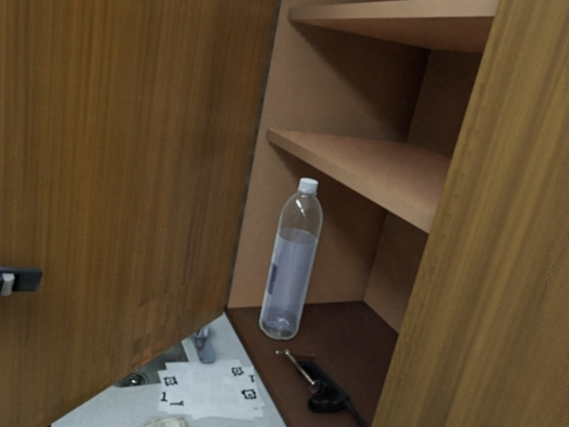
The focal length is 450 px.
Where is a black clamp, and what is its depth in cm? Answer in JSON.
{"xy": [328, 389], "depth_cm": 67.5}
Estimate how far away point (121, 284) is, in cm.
62.3
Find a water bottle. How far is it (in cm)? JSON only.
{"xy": [286, 265], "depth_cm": 77.0}
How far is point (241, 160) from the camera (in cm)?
78.5
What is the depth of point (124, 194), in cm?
57.6
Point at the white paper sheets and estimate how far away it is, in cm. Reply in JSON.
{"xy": [212, 386], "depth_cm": 140.1}
